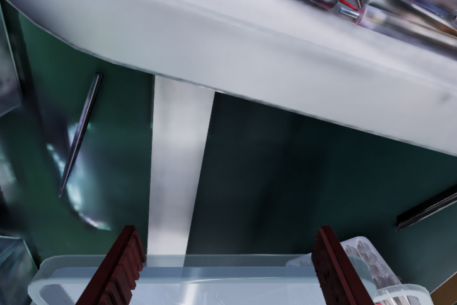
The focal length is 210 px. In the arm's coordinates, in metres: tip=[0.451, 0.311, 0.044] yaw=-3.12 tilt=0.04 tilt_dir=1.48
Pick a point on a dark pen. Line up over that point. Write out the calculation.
Dark pen: pixel (80, 132)
Spot straight below the gripper: (230, 156)
Offset right in the picture ≈ -0.108 m
Offset up in the picture ≈ 0.023 m
Picture right, in the arm's axes = (cos(yaw), sin(yaw)) = (cos(-3.12), sin(-3.12)) = (-1.000, -0.022)
Picture up, in the arm's axes = (-sin(yaw), cos(yaw)) = (0.022, -1.000)
Move = offset right × picture right + offset up × picture up = -0.108 × (-1.000, -0.022) + 0.023 × (0.022, -1.000) = (0.109, -0.021) m
Target = tip + move = (0.451, 0.311) + (0.109, -0.021) = (0.560, 0.290) m
Distance to move = √(0.109² + (-0.021)²) = 0.111 m
Already lined up (within 0.02 m)? 0.111 ≥ 0.02, so no
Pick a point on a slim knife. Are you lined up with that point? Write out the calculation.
Slim knife: pixel (444, 198)
Spot straight below the gripper: (230, 156)
Offset right in the picture ≈ 0.180 m
Offset up in the picture ≈ -0.038 m
Picture right, in the arm's axes = (cos(yaw), sin(yaw)) = (cos(-3.12), sin(-3.12)) = (-1.000, -0.022)
Picture up, in the arm's axes = (-sin(yaw), cos(yaw)) = (0.022, -1.000)
Move = offset right × picture right + offset up × picture up = 0.180 × (-1.000, -0.022) + (-0.038) × (0.022, -1.000) = (-0.181, 0.034) m
Target = tip + move = (0.451, 0.311) + (-0.181, 0.034) = (0.270, 0.345) m
Distance to move = √((-0.181)² + 0.034²) = 0.184 m
Lined up (within 0.02 m)? 0.184 ≥ 0.02, so no
